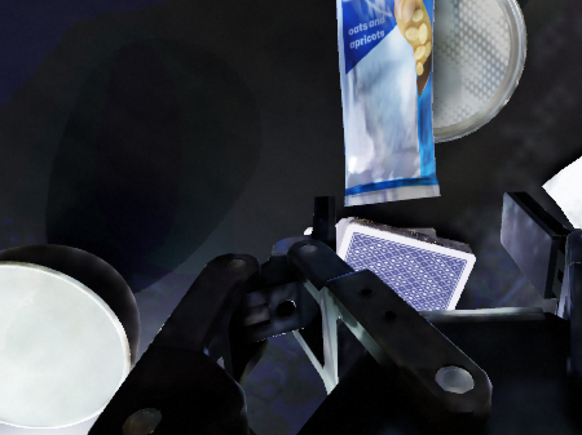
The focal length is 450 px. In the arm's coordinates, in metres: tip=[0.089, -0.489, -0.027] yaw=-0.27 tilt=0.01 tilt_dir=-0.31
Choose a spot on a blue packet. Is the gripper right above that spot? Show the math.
Blue packet: at (391, 143)
Going straight down, the gripper lands at: (397, 172)
Offset right in the picture ≈ -0.003 m
Offset up in the picture ≈ 0.016 m
Picture right, in the arm's axes = (cos(yaw), sin(yaw)) = (cos(-0.27), sin(-0.27)) = (0.964, -0.267)
Picture up, in the arm's axes = (-sin(yaw), cos(yaw)) = (0.267, 0.964)
Move = offset right × picture right + offset up × picture up = -0.003 × (0.964, -0.267) + 0.016 × (0.267, 0.964) = (0.001, 0.016) m
Target = tip + move = (0.089, -0.489) + (0.001, 0.016) = (0.090, -0.473) m
Distance to move = √(0.001² + 0.016²) = 0.016 m
Lined up (within 0.02 m)? 0.016 < 0.02, so yes
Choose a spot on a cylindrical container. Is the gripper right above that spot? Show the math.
Cylindrical container: at (492, 109)
Going straight down, the gripper lands at: (397, 172)
Offset right in the picture ≈ 0.049 m
Offset up in the picture ≈ 0.027 m
Picture right, in the arm's axes = (cos(yaw), sin(yaw)) = (cos(-0.27), sin(-0.27)) = (0.964, -0.267)
Picture up, in the arm's axes = (-sin(yaw), cos(yaw)) = (0.267, 0.964)
Move = offset right × picture right + offset up × picture up = 0.049 × (0.964, -0.267) + 0.027 × (0.267, 0.964) = (0.054, 0.013) m
Target = tip + move = (0.089, -0.489) + (0.054, 0.013) = (0.143, -0.476) m
Distance to move = √(0.054² + 0.013²) = 0.056 m
Lined up (within 0.02 m)? 0.056 ≥ 0.02, so no
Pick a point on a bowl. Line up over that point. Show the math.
Bowl: at (65, 336)
Going straight down, the gripper lands at: (397, 172)
Offset right in the picture ≈ -0.218 m
Offset up in the picture ≈ -0.131 m
Picture right, in the arm's axes = (cos(yaw), sin(yaw)) = (cos(-0.27), sin(-0.27)) = (0.964, -0.267)
Picture up, in the arm's axes = (-sin(yaw), cos(yaw)) = (0.267, 0.964)
Move = offset right × picture right + offset up × picture up = -0.218 × (0.964, -0.267) + (-0.131) × (0.267, 0.964) = (-0.245, -0.068) m
Target = tip + move = (0.089, -0.489) + (-0.245, -0.068) = (-0.156, -0.557) m
Distance to move = √((-0.245)² + (-0.068)²) = 0.254 m
Already lined up (within 0.02 m)? 0.254 ≥ 0.02, so no
